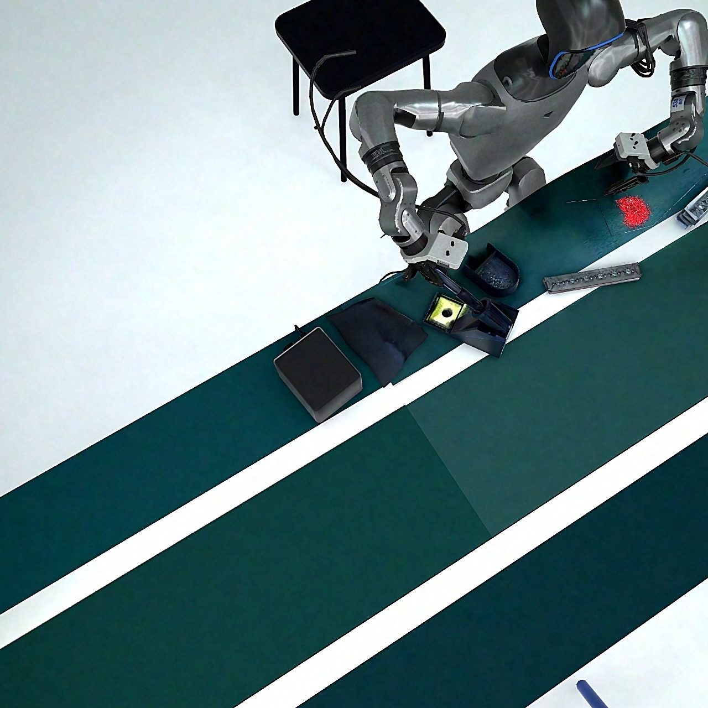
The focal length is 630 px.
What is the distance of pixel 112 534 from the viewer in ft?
3.90

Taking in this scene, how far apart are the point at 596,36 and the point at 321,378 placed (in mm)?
712

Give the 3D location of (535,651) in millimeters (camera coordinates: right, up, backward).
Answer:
(317, -521, -1099)

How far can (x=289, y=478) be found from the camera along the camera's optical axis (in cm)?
121.5

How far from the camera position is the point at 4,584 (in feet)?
3.82

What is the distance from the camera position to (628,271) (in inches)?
52.08

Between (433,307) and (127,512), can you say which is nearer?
(127,512)

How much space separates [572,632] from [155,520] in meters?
0.79

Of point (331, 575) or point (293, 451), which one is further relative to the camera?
point (293, 451)

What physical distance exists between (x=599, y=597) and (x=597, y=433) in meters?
0.30

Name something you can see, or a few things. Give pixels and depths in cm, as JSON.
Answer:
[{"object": "soldering iron stand", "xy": [481, 329], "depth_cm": 121.1}, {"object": "yellow sponge", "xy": [438, 319], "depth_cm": 130.4}, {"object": "dark scrap tray", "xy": [488, 277], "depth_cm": 134.0}, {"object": "soldering station", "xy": [328, 383], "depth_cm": 117.9}, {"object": "studded strip", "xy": [636, 272], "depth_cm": 132.1}, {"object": "dark cloth", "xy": [371, 320], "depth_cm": 130.2}]

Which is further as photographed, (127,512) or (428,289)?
(428,289)

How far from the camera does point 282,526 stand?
1185 millimetres

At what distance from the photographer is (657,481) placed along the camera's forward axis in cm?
119.0

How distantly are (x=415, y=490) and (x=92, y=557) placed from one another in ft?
2.03

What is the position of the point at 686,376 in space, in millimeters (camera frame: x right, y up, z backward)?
(664, -45, -1258)

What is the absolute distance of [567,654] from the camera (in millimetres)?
1096

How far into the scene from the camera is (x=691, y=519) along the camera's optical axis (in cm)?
116.5
